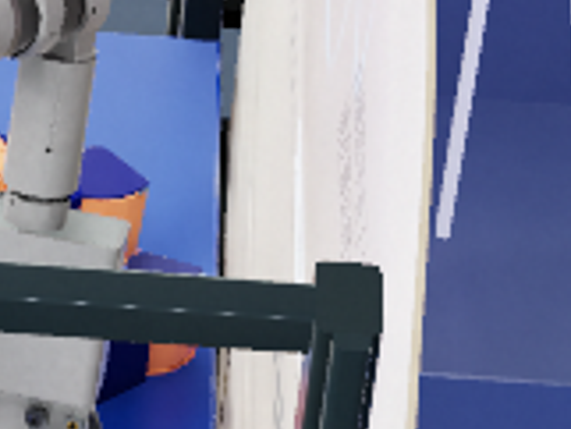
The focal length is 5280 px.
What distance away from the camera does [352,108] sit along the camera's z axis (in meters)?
2.541

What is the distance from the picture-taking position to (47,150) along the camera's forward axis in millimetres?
2735

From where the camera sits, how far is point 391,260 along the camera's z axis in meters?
2.356

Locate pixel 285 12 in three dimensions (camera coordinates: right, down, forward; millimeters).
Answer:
(0, -109, 2837)

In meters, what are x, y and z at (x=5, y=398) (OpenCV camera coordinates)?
(-0.148, 0.098, 2.799)

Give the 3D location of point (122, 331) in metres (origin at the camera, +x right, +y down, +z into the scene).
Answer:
(-0.059, 0.042, 1.914)

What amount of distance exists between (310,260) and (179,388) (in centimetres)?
53.7

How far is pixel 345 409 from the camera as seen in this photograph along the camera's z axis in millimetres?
1917

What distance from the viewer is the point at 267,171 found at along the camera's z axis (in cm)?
285.9

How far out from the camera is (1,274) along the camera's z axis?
6.268ft

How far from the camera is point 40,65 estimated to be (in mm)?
2719

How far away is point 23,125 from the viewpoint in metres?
2.735

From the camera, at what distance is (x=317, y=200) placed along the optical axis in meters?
2.571
